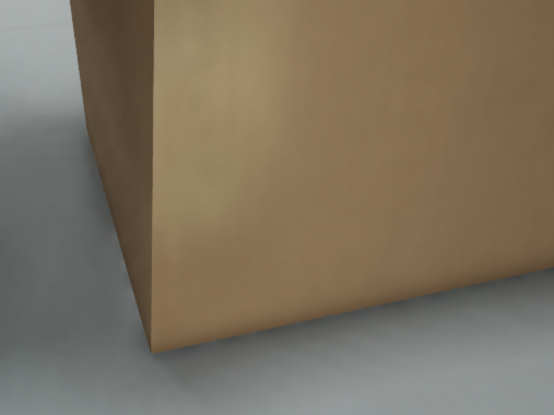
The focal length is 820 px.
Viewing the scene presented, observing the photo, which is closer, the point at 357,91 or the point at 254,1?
the point at 254,1

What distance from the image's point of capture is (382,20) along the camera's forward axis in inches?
11.46

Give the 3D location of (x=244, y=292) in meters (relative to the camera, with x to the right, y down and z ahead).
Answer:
(-0.013, 0.034, 0.327)

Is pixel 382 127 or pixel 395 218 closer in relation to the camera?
pixel 382 127

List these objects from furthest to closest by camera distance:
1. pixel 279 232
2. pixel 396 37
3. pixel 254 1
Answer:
1. pixel 279 232
2. pixel 396 37
3. pixel 254 1

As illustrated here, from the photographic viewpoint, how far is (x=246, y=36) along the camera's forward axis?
0.275 meters

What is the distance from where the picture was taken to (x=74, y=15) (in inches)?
17.25

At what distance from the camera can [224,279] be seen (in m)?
0.320

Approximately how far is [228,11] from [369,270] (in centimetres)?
12.9

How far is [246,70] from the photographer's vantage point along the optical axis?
28.1cm

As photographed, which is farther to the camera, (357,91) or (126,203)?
(126,203)

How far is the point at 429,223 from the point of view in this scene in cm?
34.1

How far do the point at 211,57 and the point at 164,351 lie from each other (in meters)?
0.123

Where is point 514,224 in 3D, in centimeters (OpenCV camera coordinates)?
(10.3, 0.7, 35.5)

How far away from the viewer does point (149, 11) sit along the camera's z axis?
0.263 metres

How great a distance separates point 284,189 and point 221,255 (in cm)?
3.5

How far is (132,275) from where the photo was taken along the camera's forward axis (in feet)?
1.168

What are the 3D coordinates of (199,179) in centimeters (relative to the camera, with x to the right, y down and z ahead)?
(-2.8, -1.0, 29.5)

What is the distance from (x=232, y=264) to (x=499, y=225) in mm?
120

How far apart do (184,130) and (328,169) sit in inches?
2.40

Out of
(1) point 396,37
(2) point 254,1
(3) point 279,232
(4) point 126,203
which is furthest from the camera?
(4) point 126,203

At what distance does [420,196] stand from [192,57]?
115 millimetres

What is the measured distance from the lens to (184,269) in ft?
1.021
